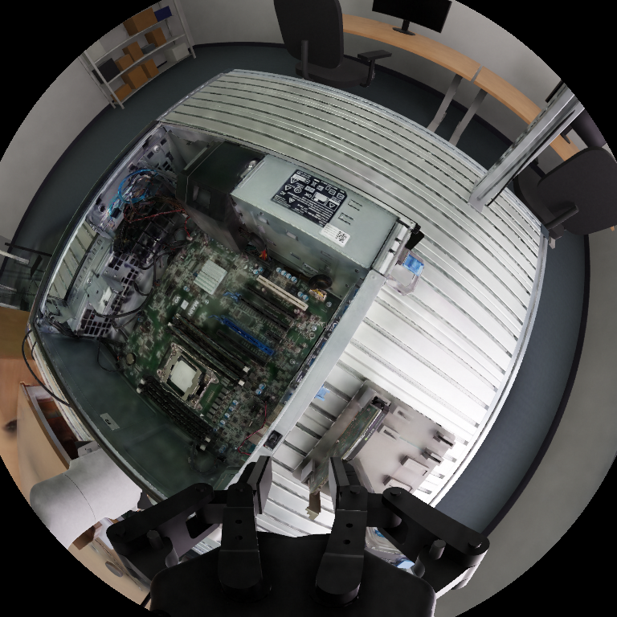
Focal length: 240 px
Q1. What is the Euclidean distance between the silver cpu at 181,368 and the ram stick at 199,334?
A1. 7.2 centimeters.

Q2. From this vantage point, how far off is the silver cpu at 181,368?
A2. 32.5 centimeters.

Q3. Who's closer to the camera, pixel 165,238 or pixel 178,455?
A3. Pixel 178,455.

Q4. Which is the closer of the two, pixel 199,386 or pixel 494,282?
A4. Pixel 199,386.

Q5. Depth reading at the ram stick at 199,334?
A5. 31.2 centimeters.

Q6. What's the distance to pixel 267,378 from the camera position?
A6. 33.1 centimeters.

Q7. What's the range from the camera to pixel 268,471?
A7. 11.7 centimeters.

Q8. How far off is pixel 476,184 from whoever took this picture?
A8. 39.5 centimeters.

